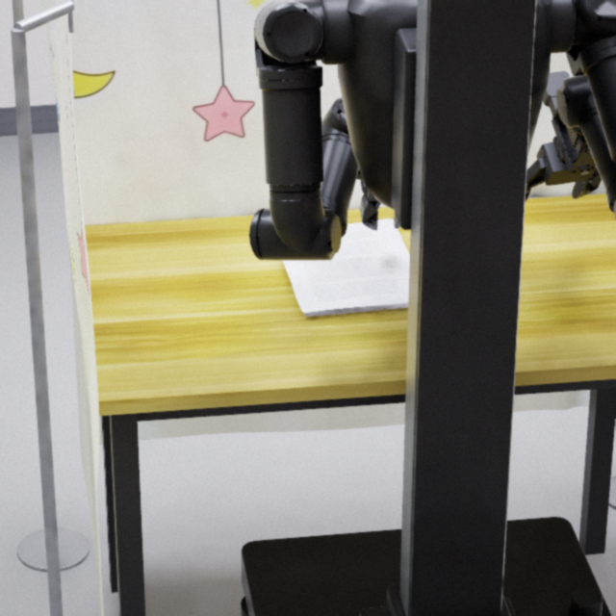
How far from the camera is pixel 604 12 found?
314.8cm

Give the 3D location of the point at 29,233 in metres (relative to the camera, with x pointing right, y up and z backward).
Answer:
(-0.363, 0.097, -2.863)

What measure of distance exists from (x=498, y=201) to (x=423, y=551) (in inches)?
23.20

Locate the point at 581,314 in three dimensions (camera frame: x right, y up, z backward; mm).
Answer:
(444, -10, -3564)

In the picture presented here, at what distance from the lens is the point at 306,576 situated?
12.117 feet

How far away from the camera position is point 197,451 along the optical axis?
4574 millimetres

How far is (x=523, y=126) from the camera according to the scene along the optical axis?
9.899 ft

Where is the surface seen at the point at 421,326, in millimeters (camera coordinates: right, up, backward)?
(162, -27, -3148)

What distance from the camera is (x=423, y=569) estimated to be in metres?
3.353

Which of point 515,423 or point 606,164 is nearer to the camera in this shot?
point 606,164

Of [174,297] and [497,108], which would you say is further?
[174,297]

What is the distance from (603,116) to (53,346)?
208.0 centimetres

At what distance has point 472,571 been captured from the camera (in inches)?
132.61

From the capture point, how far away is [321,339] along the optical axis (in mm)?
3491

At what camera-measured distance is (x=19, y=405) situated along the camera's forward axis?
4735mm

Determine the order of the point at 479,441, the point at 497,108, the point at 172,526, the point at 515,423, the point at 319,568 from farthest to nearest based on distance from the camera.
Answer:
the point at 515,423 → the point at 172,526 → the point at 319,568 → the point at 479,441 → the point at 497,108

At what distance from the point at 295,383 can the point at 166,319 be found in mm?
291

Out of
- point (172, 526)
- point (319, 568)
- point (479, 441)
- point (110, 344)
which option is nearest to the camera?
point (479, 441)

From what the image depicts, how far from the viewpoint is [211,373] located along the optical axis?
3.395 metres

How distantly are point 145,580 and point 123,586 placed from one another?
2.133 ft

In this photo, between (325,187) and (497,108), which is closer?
(497,108)

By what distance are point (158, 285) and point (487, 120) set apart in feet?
2.755

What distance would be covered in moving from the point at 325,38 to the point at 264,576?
101.5 centimetres
